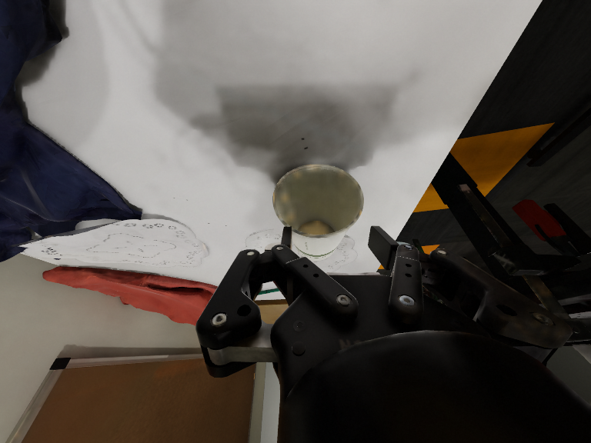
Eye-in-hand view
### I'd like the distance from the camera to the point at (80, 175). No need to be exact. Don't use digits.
Twenty centimetres.

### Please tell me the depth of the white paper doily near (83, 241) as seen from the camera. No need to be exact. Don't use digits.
Twenty-seven centimetres.

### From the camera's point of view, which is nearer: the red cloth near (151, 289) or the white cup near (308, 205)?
The white cup.

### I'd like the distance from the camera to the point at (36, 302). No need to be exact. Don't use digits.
Forty-two centimetres.

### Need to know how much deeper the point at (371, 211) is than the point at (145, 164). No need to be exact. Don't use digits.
Seven centimetres.

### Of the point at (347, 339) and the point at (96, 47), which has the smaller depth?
The point at (347, 339).

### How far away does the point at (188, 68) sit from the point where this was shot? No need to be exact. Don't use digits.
Thirteen centimetres.

